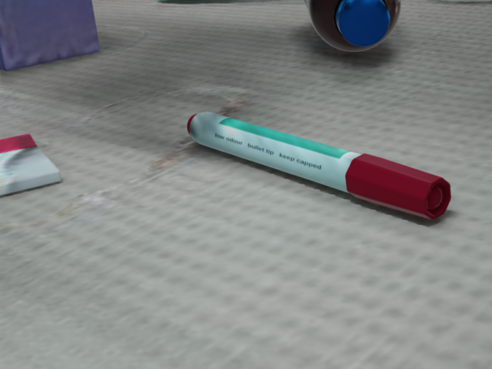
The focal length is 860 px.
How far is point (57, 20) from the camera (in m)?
0.58
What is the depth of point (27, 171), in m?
0.37
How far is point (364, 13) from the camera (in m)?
0.48
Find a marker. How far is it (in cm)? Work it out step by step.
Position in the image: (300, 154)
Endpoints: (265, 165), (276, 130)
Size in the image = sqrt((276 - 265)^2 + (165 - 130)^2) = 37 px
Actual size ≈ 1.5 cm
Distance from the camera = focal length * actual size / size in the image = 860 * 1.5 / 37 = 34.9 cm
